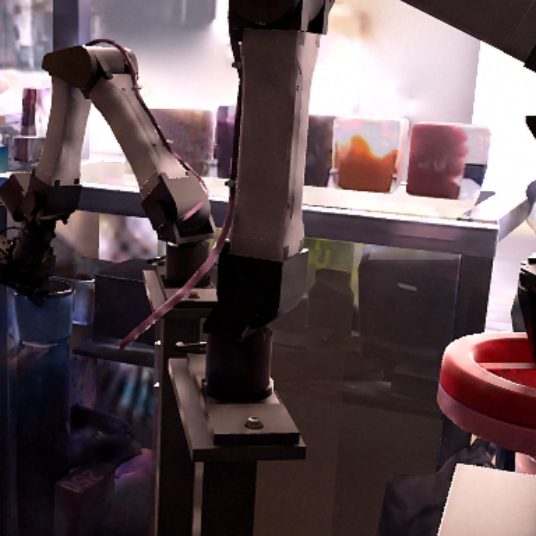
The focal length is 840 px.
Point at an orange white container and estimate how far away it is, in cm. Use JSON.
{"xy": [355, 151], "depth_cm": 156.5}
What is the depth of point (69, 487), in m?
1.705
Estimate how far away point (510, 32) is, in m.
0.614
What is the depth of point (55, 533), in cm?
174.9
